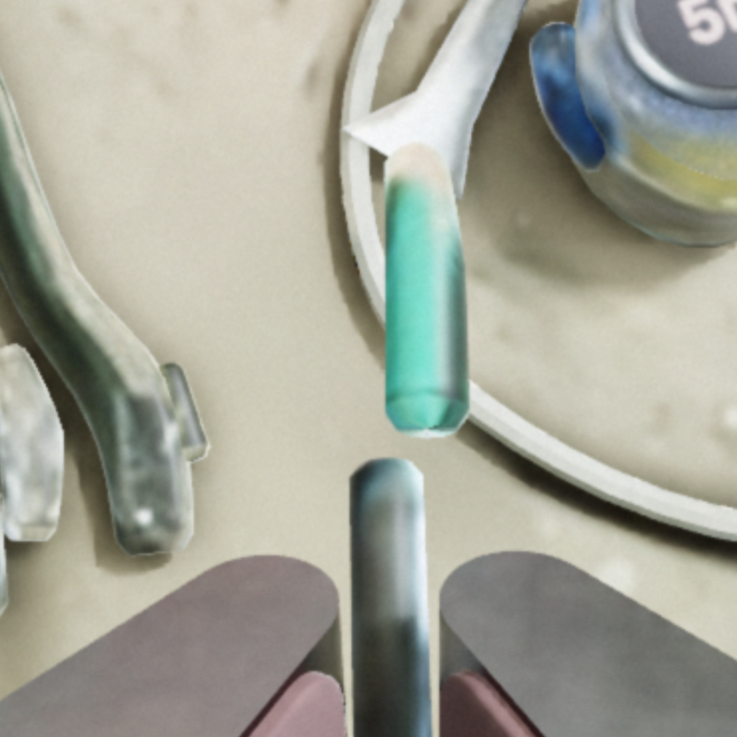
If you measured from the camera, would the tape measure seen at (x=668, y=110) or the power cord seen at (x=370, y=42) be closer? the tape measure
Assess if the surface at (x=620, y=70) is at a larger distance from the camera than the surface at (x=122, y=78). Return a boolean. false
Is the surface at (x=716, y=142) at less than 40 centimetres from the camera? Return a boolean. true
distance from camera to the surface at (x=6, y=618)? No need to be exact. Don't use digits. twenty-eight centimetres
